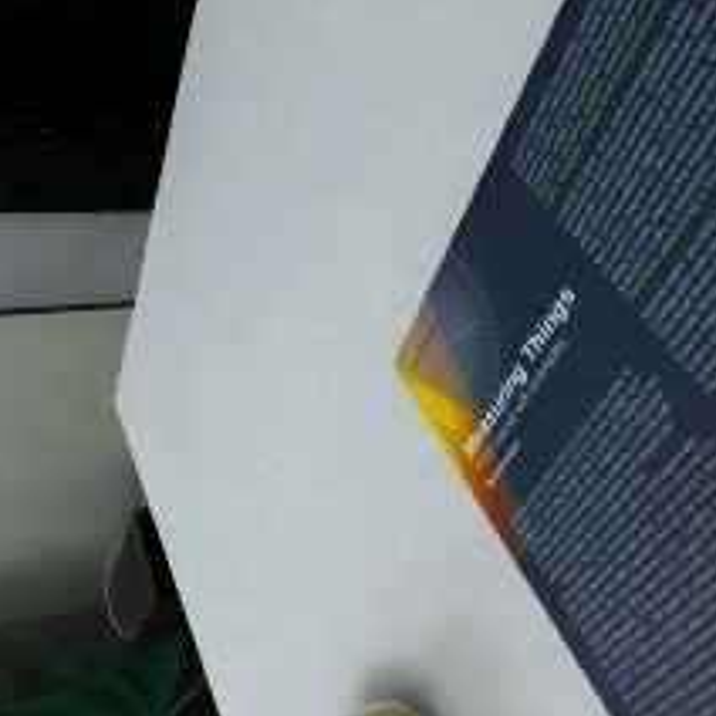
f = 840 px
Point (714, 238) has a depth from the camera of 22.6 cm.
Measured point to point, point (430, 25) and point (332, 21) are 8.9 cm apart.
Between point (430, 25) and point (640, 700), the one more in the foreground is point (640, 700).
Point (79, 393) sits 163.2 cm from the camera.
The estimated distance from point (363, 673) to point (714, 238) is 37.6 cm.
